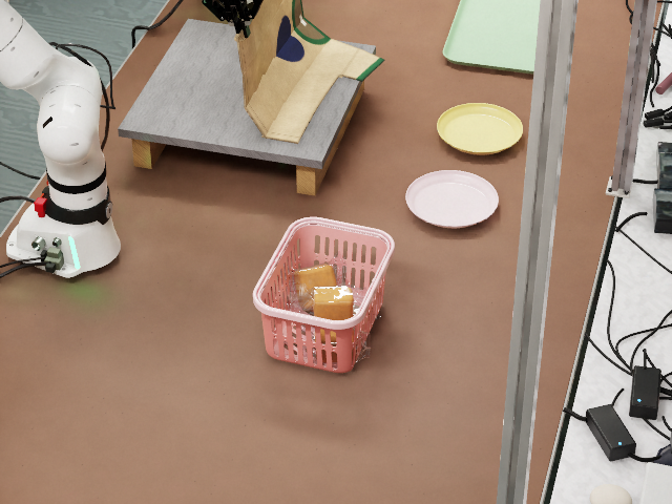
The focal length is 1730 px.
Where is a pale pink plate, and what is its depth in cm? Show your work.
Pixel: (465, 194)
Edges: (406, 198), (498, 198)
Size in pixels = 498 − 406 = 92 px
True size ≈ 18.9 cm
Depth = focal length × true size ÷ size in pixels = 1730 × 18.9 ÷ 92 = 355.4 cm
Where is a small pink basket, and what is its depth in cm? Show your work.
Pixel: (308, 255)
Edges: (302, 365), (335, 220)
Size in pixels = √((335 − 302)² + (365 − 220)²) = 149 px
True size ≈ 29.3 cm
Depth = focal length × true size ÷ size in pixels = 1730 × 29.3 ÷ 149 = 340.2 cm
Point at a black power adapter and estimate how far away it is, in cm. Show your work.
Pixel: (604, 420)
Edges: (596, 440), (623, 424)
Size in pixels = √((623 − 596)² + (440 − 424)²) = 31 px
True size ≈ 5.5 cm
Depth = focal length × true size ÷ size in pixels = 1730 × 5.5 ÷ 31 = 306.9 cm
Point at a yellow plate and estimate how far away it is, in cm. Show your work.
Pixel: (474, 138)
Edges: (436, 129), (522, 129)
Size in pixels = 522 − 436 = 86 px
True size ≈ 18.6 cm
Depth = focal length × true size ÷ size in pixels = 1730 × 18.6 ÷ 86 = 374.2 cm
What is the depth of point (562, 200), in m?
3.582
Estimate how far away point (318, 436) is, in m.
3.047
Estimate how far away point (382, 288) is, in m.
3.275
